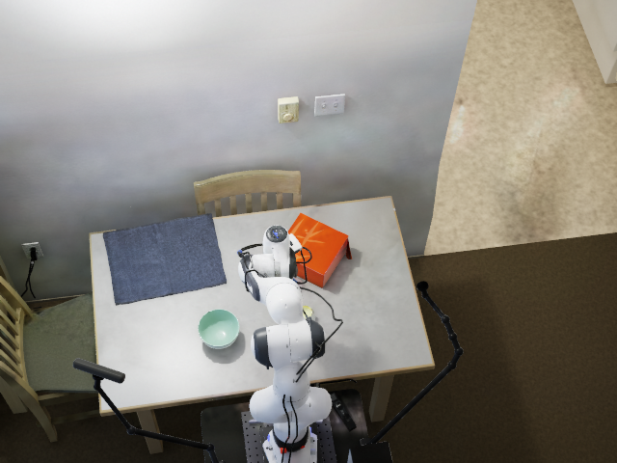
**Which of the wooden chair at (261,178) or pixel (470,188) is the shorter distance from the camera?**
The wooden chair at (261,178)

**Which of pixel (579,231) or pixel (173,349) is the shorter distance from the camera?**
Pixel (173,349)

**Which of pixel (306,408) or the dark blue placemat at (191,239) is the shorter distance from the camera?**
Pixel (306,408)

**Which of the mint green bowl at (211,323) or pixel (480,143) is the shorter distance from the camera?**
The mint green bowl at (211,323)

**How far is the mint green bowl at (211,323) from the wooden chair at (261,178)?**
Approximately 0.62 m

